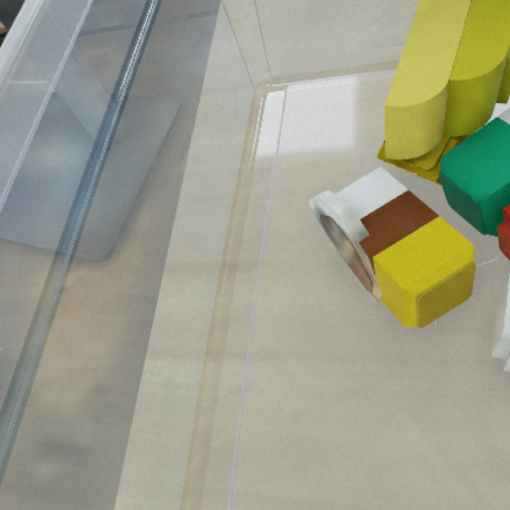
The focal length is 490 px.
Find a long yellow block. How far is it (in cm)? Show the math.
Pixel: (440, 71)
Edge pixels: (398, 65), (509, 94)
Size in pixels = sqrt((509 - 398)**2 + (94 - 65)**2) = 115 px
True size ~ 5.0 cm
Depth = focal length * true size / size in pixels = 490 * 5.0 / 115 = 21.3 cm
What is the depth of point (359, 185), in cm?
21.8
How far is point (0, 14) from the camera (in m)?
0.392
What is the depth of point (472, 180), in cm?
20.4
